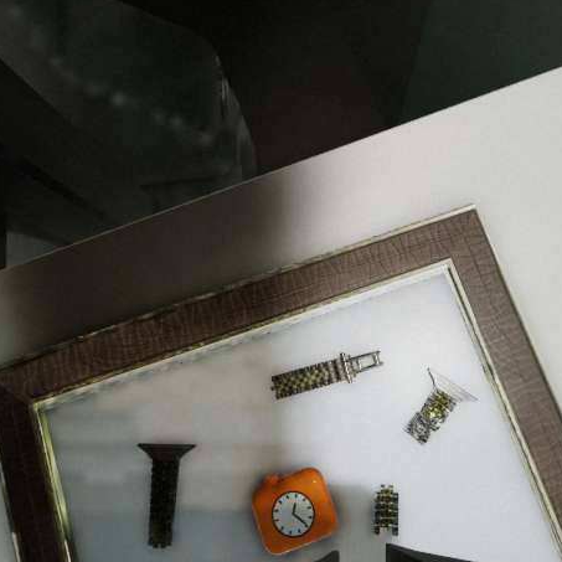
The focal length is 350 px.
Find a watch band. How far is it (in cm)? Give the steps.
Pixel: (437, 411)
Edges: (416, 440), (453, 383)
Apparent size = √((453 - 416)² + (440 - 383)²) = 68 px
Physical size ≈ 3.8 cm
Depth = focal length × physical size / apparent size = 350 × 3.8 / 68 = 19.6 cm
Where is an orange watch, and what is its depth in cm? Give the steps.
Pixel: (283, 503)
Edges: (257, 521), (329, 495)
Apparent size = √((329 - 257)² + (521 - 495)²) = 77 px
Physical size ≈ 4.0 cm
Depth = focal length × physical size / apparent size = 350 × 4.0 / 77 = 18.2 cm
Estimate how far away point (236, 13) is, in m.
1.079
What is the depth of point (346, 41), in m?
1.063
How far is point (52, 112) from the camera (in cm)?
47.1
